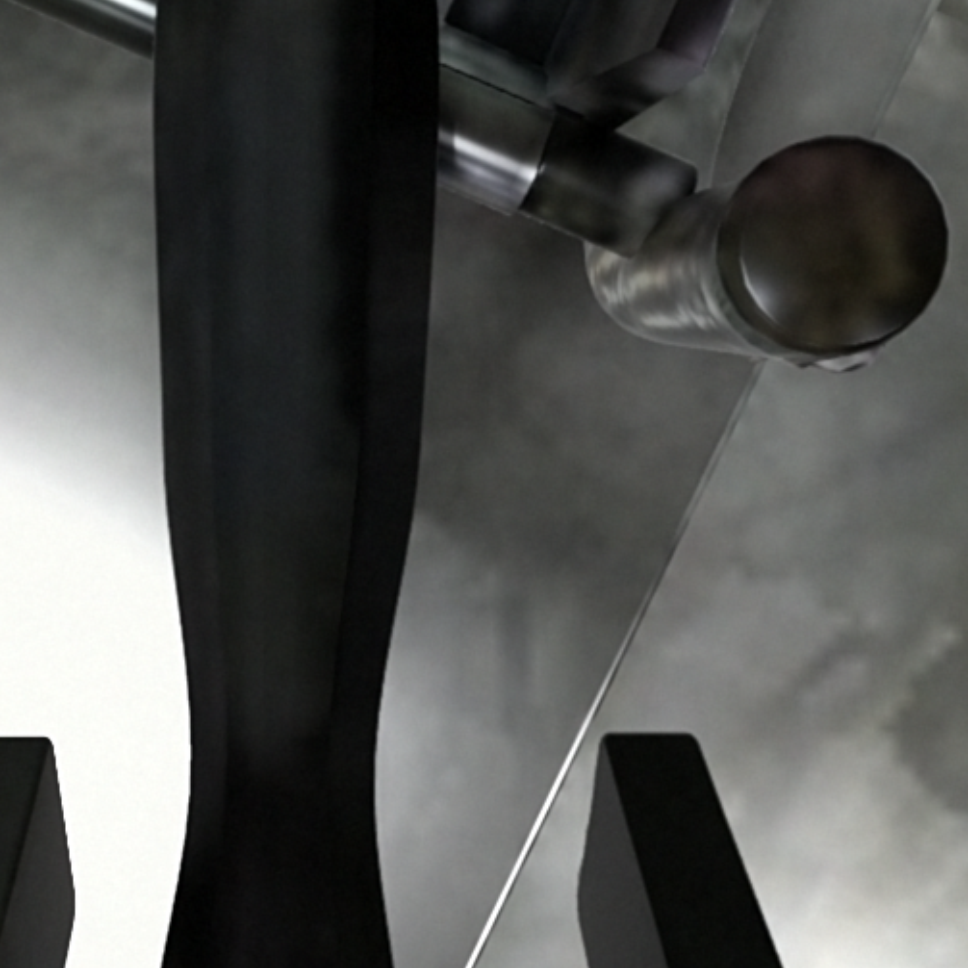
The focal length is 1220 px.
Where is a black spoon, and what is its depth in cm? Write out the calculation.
Pixel: (303, 480)
Edge pixels: (161, 421), (423, 425)
Span in pixels = sqrt((423 - 161)^2 + (425 - 421)^2) = 262 px
Actual span: about 2.3 cm
Distance = focal length * actual span / span in pixels = 1220 * 2.3 / 262 = 10.7 cm
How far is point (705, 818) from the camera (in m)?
0.086
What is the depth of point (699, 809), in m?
0.086
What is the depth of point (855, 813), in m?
0.356
